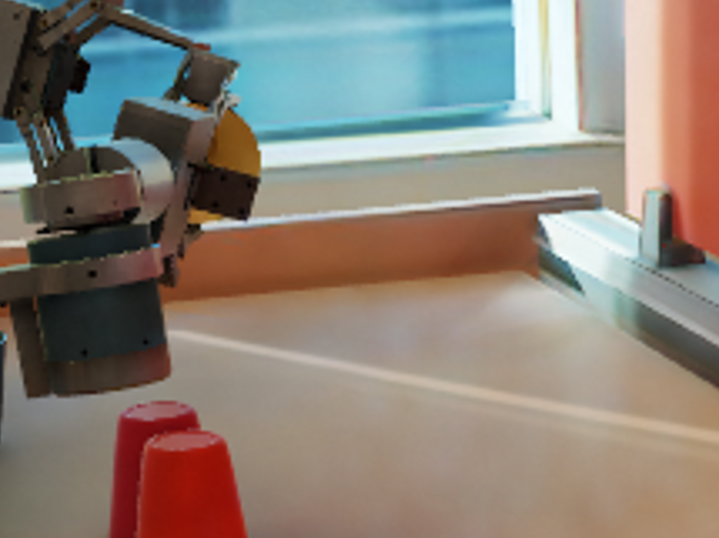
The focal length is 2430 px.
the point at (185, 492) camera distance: 5.0 feet
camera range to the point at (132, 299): 3.8 feet
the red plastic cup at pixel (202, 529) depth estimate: 5.0 feet
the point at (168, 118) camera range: 4.3 feet
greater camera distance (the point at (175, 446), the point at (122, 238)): The point at (175, 446)
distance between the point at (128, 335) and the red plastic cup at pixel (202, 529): 1.3 feet
